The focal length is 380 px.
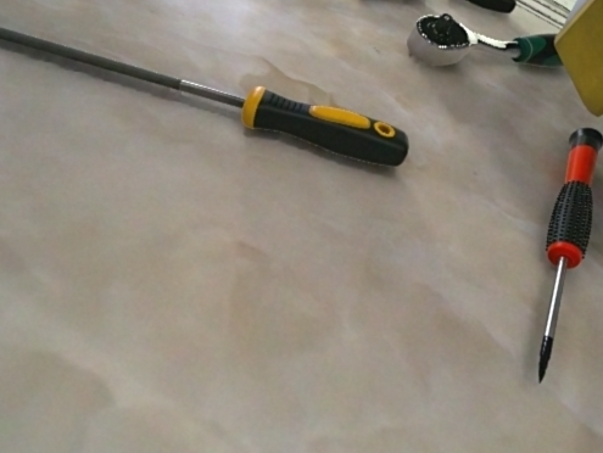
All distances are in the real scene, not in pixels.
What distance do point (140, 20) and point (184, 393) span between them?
145 millimetres

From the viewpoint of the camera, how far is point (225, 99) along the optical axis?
0.435ft

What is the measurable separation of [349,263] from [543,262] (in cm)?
7.9

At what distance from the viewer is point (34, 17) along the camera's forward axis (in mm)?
144

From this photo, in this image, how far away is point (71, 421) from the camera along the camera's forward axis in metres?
0.08

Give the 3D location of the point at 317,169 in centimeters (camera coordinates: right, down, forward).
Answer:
(0.7, -2.1, 13.4)

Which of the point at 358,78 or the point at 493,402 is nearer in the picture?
the point at 493,402

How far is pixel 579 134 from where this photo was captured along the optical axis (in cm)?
17.3

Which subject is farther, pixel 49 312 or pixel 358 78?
pixel 358 78

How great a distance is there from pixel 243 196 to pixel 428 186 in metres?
0.07

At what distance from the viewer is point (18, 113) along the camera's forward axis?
4.73 inches

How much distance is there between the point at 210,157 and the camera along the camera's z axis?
0.13 metres

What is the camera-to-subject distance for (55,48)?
0.13 metres

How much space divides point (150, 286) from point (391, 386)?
0.07 metres

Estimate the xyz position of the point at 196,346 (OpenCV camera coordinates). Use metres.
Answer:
(-0.023, 0.027, 0.096)

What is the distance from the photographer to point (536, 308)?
0.12 metres

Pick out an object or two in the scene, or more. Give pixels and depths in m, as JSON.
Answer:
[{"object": "red black small screwdriver", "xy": [569, 249], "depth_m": 0.124}, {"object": "green handled ratchet wrench", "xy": [450, 42], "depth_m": 0.187}]

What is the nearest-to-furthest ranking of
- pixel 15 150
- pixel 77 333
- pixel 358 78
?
pixel 77 333, pixel 15 150, pixel 358 78
